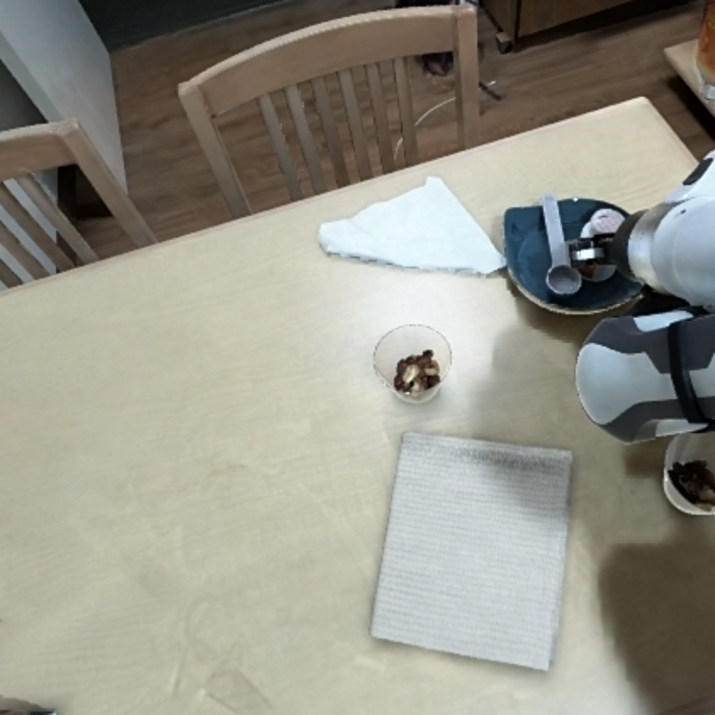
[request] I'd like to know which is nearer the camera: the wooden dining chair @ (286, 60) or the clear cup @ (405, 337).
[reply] the clear cup
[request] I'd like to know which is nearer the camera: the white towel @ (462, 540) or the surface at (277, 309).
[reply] the white towel @ (462, 540)
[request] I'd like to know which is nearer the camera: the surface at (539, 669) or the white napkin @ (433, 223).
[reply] the surface at (539, 669)
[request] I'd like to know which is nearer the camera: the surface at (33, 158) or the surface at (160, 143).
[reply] the surface at (33, 158)
